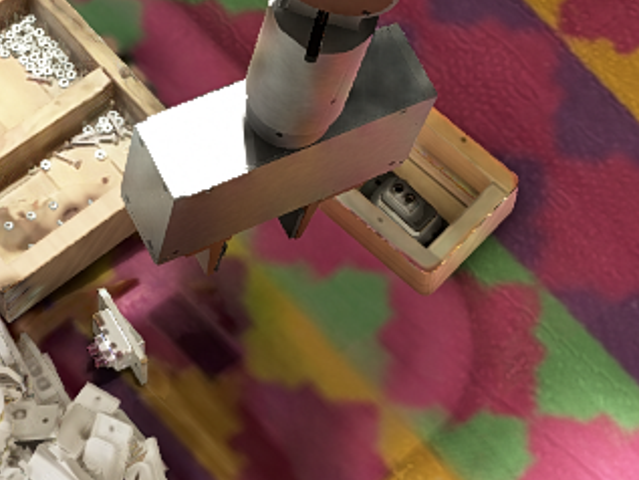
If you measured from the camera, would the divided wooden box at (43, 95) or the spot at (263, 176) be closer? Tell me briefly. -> It's the spot at (263, 176).
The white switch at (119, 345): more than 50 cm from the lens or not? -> yes
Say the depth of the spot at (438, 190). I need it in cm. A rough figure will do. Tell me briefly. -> 137 cm.
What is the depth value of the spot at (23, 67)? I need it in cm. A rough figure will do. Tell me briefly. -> Its depth is about 139 cm.
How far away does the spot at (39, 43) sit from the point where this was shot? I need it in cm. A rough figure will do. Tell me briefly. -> Close to 139 cm.
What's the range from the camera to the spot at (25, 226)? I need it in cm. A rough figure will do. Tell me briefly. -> Roughly 135 cm.
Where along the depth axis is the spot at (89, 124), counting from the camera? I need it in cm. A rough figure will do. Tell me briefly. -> It's 137 cm away.
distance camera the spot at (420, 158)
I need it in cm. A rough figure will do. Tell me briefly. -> 137 cm or so.
